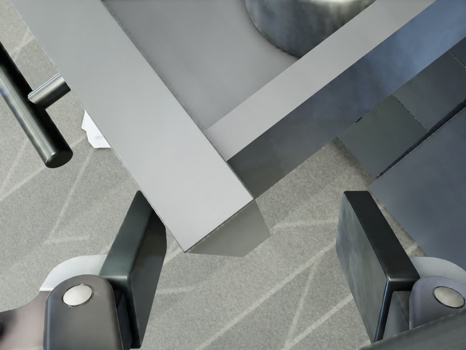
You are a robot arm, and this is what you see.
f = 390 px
how much do i slide the jaws over and up or down so they're lined up on the spot at (x=145, y=53)
Reply in plain English.

The move is 2.2 in to the left and 0.9 in up.

How would the gripper need to translate, in its own coordinates, for its tips to touch the spot at (x=52, y=38)? Reply in plain English.

Estimate: 2.1 in to the left, 1.9 in up and 0.4 in forward.

Is the spot at (x=430, y=45) within a radius of 2 in around the gripper fingertips?

No

Along the approach vector, what's the offset from the TCP to the spot at (x=145, y=53)? Reply in plain English.

5.2 in from the fingertips.

